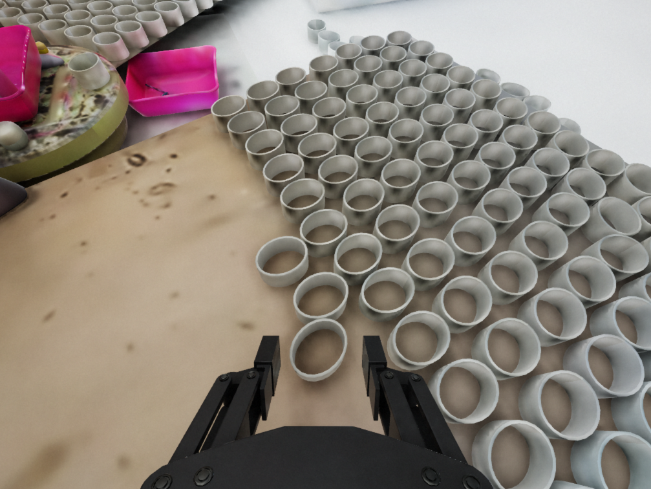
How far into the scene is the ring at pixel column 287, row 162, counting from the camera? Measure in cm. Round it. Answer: Approximately 24 centimetres
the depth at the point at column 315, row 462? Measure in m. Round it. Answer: Approximately 0.08 metres
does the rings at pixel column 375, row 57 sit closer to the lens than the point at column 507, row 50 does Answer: Yes
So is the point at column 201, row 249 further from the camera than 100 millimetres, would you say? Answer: Yes
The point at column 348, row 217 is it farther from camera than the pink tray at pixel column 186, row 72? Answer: No
